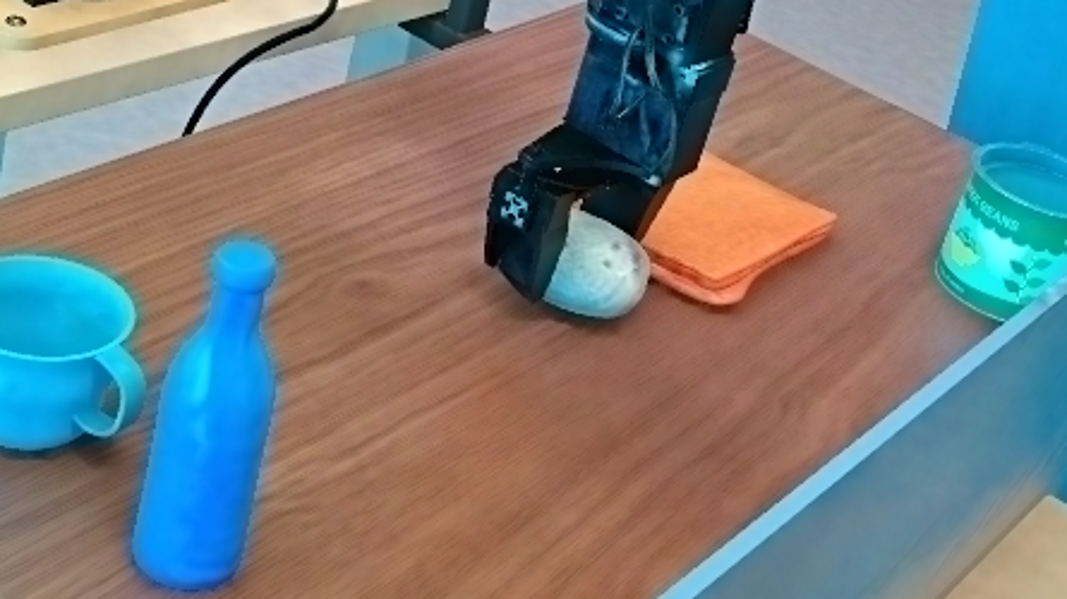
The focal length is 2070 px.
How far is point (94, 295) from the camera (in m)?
0.66
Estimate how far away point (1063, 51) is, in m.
1.13
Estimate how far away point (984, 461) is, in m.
0.63
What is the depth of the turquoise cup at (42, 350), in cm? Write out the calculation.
Actual span ≈ 6.4 cm
Edges: (33, 256), (53, 447)
Apparent span = √((53 − 33)² + (447 − 256)²) = 192 px
Distance from the camera = focal length × actual span / apparent span = 2070 × 6.4 / 192 = 69.0 cm
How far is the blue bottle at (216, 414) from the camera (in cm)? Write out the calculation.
Actual span ≈ 3.2 cm
Edges: (158, 403), (270, 426)
Apparent span = √((270 − 158)² + (426 − 403)²) = 114 px
Distance from the camera = focal length × actual span / apparent span = 2070 × 3.2 / 114 = 58.1 cm
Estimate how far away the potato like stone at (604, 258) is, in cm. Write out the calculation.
Actual span ≈ 3.5 cm
Edges: (587, 313), (615, 228)
Apparent span = √((615 − 587)² + (313 − 228)²) = 89 px
Distance from the camera = focal length × actual span / apparent span = 2070 × 3.5 / 89 = 81.4 cm
